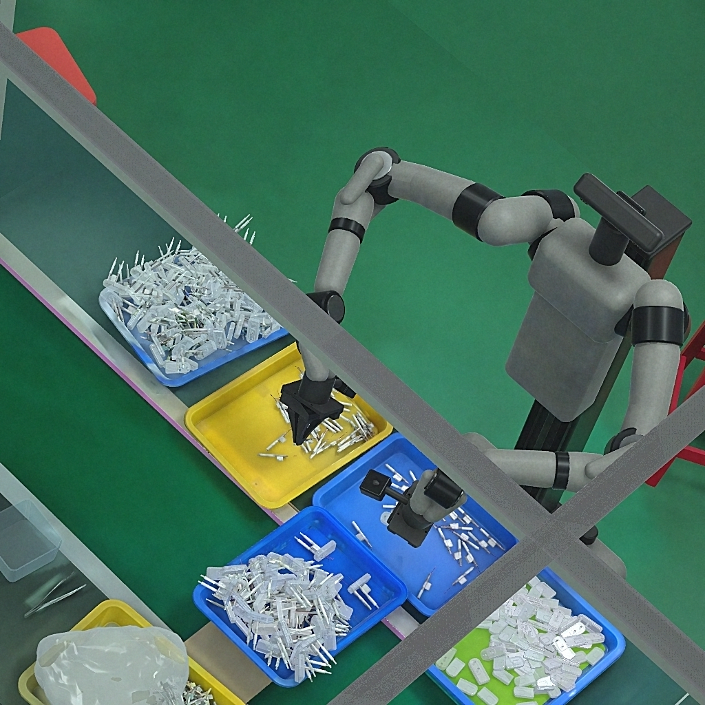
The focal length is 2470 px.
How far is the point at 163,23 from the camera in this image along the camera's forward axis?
6113mm

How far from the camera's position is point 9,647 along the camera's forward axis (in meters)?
4.192

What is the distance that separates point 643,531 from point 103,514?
154.1 centimetres

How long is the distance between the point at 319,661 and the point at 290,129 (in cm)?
207.4

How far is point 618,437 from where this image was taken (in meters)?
4.110

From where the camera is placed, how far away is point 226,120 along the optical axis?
19.571 feet

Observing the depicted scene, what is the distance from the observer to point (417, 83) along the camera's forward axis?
20.196ft

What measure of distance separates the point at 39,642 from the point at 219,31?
2.327 m

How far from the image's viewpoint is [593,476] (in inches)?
160.73

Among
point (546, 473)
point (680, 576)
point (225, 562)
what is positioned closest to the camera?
point (546, 473)

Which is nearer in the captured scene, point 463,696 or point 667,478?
point 463,696

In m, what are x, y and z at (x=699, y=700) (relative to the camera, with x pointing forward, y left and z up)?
(3.198, -0.449, -0.451)

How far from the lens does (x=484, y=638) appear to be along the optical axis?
14.286 feet

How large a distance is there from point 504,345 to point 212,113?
92.6 centimetres

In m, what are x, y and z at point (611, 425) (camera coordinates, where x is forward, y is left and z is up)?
(5.639, -0.592, -0.166)

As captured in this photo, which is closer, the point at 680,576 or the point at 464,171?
the point at 680,576

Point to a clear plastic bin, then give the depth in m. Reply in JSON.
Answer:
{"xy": [19, 559], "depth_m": 4.296}

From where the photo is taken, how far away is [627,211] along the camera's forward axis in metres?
4.172
